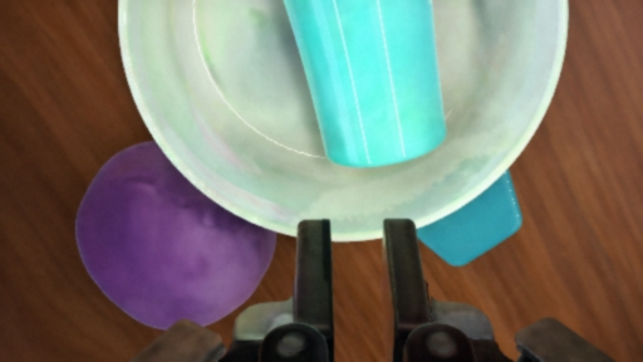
What does the arm have to do, in the gripper's frame, to bring its fingertips to the spot at pixel (398, 94)? Round it.
Answer: 2 centimetres to the right, 1 centimetre up, 7 centimetres forward
Looking down from my wrist, is the spot at pixel (515, 50) off to my left?
a: Yes
b: No
Answer: b: No
If the gripper were to line up with the spot at pixel (631, 58), would it shift left or right?
a: right
b: left
Answer: a: right
How far forward, along the gripper's axis, is the spot at pixel (515, 50) from the tips of the jaws?
a: 29 centimetres
b: 9 centimetres
c: 16 centimetres
Answer: b: 9 centimetres
